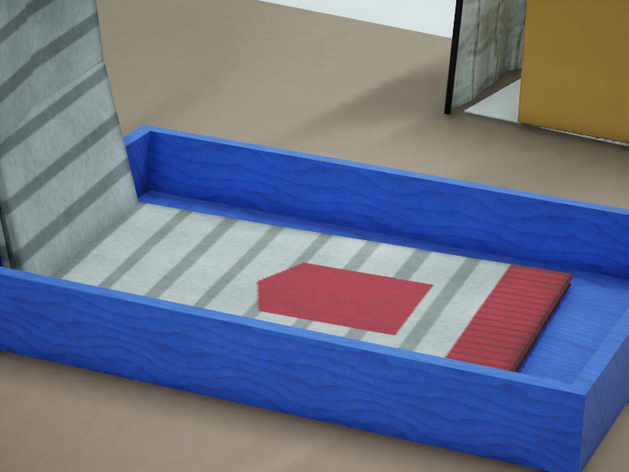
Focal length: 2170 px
Q1. Which has the larger depth value, the spot at (499, 137) or the spot at (572, 350)?
A1. The spot at (499, 137)

Q2. What's the z-distance of the spot at (622, 15) from the camera? I need it in m.
A2. 1.29 metres

Q3. In the actual world, the spot at (543, 79) is how far from the spot at (237, 100)? I need it in m.
A3. 0.20 metres

Q4. How distant is the spot at (622, 15) from the spot at (572, 350)? I need it in m.
A4. 0.33 metres

Q5. Please estimate how far the spot at (380, 212) lies from the spot at (499, 137). I need it in m.
A5. 0.19 metres

Q6. Find the distance between the spot at (356, 111) and the camera. I need it in m.
A6. 1.37 metres

